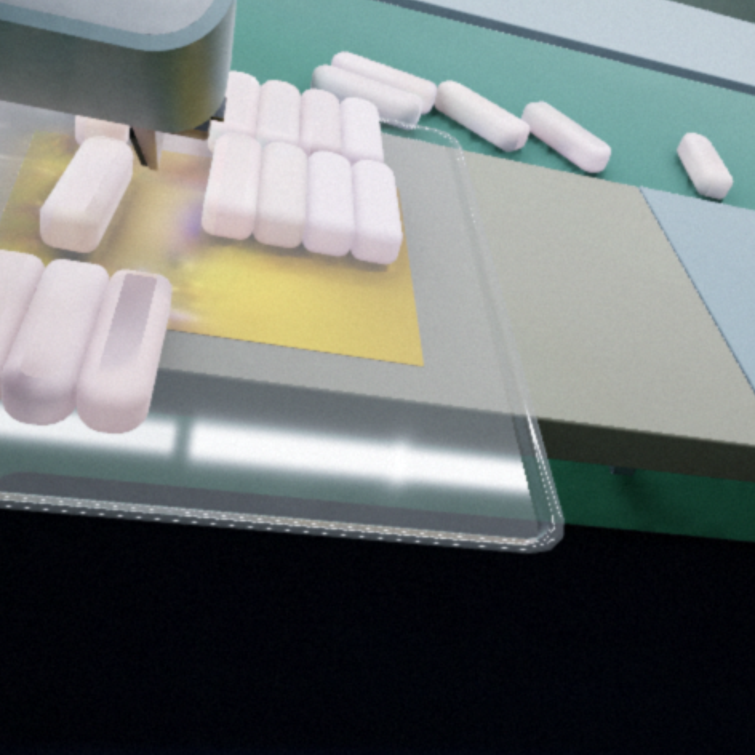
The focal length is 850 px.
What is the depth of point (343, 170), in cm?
56.3
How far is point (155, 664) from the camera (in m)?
0.614
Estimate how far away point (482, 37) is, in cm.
97.9
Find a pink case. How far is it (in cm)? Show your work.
Location: (123, 355)
Edge pixels: (89, 344), (159, 359)
Size in pixels = √((159 − 89)² + (359 − 344)²) = 72 px
Physical size ≈ 3.1 cm
Distance = focal length × physical size / size in pixels = 850 × 3.1 / 72 = 36.6 cm
